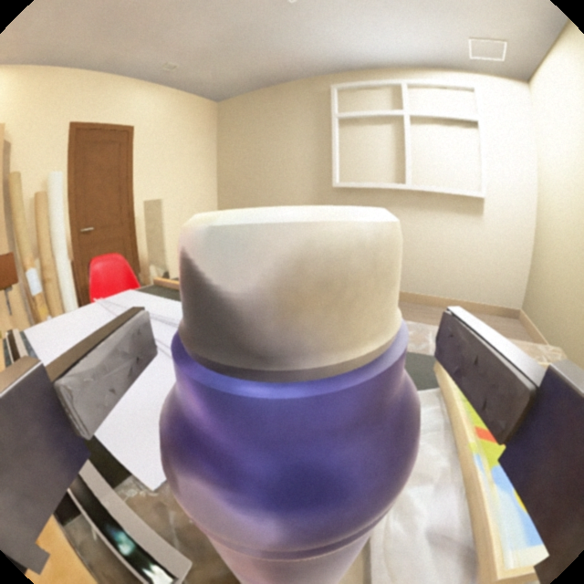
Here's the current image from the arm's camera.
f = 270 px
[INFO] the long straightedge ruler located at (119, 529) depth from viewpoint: 16.2 cm
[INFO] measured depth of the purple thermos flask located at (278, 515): 4.1 cm
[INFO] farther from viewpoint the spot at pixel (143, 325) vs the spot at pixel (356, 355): the spot at pixel (143, 325)
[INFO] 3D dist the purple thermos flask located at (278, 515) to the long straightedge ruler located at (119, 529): 30.2 cm
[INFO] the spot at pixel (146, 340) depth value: 6.8 cm
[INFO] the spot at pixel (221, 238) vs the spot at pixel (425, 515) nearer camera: the spot at pixel (221, 238)
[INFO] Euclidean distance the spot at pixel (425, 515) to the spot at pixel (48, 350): 84.0 cm
